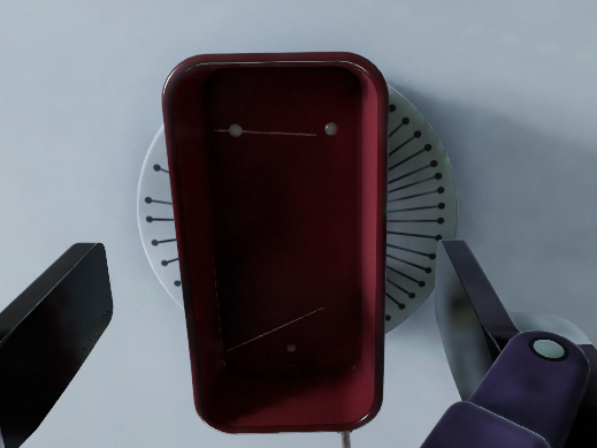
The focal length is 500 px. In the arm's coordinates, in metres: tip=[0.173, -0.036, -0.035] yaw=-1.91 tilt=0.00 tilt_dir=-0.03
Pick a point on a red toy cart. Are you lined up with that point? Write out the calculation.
Red toy cart: pixel (298, 205)
Spot straight below the gripper: (279, 246)
Gap right in the image ≈ 0.005 m
Gap up in the image ≈ 0.012 m
Image right, in the arm's axes = (cos(yaw), sin(yaw)) = (cos(-1.91), sin(-1.91)) = (-0.333, -0.943)
Image up, in the arm's axes = (-sin(yaw), cos(yaw)) = (0.943, -0.333)
Move = gap right × image right + gap up × image up = 0.005 × (-0.333, -0.943) + 0.012 × (0.943, -0.333) = (0.010, -0.009) m
Target = tip + move = (0.173, -0.036) + (0.010, -0.009) = (0.183, -0.045) m
Length of the move = √(0.010² + (-0.009)²) = 0.013 m
Lined up (within 0.02 m)? 0.013 < 0.02, so yes
